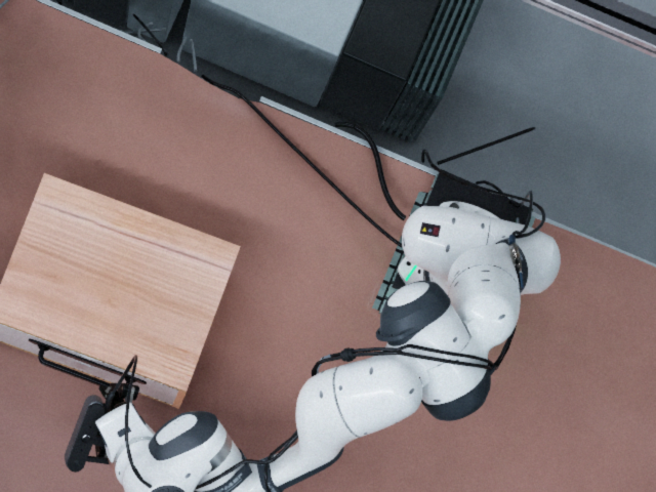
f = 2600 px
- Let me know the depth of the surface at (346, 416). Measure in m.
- 3.82 metres
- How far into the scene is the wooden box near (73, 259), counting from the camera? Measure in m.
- 4.24 metres
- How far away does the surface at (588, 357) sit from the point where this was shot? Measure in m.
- 4.52 metres
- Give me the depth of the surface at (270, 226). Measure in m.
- 4.50 metres
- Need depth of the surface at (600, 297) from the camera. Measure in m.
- 4.54 metres
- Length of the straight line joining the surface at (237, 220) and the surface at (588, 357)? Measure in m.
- 0.65 metres
